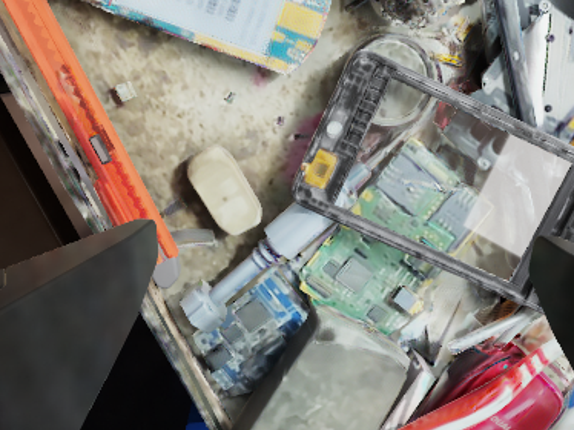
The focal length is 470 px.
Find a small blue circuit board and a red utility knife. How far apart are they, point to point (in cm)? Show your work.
Small blue circuit board: at (232, 360), depth ≈ 19.8 cm
Red utility knife: at (69, 74), depth ≈ 17.2 cm
Gap in the image plane ≈ 12.8 cm
Depth gap = 19.8 - 17.2 = 2.6 cm
Total distance = sqrt(gap in the image plane^2 + depth gap^2) = sqrt(12.8^2 + 2.6^2) = 13.1 cm
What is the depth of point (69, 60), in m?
0.17
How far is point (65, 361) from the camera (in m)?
0.07
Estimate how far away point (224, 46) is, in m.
0.18
